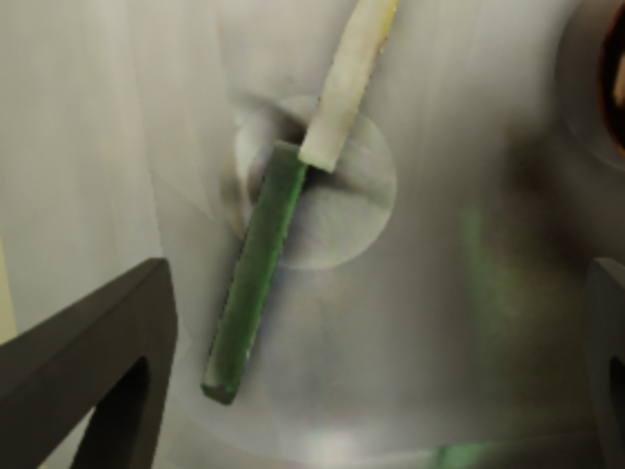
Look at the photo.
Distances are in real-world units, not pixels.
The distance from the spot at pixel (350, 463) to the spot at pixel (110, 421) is 0.207 meters.
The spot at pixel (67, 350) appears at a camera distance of 0.086 meters.
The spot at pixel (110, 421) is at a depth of 0.110 meters.
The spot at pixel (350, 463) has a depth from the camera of 0.304 meters.
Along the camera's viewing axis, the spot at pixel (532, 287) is 0.298 meters out.
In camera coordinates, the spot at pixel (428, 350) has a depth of 0.306 meters.
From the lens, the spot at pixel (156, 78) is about 0.284 meters away.
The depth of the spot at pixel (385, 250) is 0.298 meters.
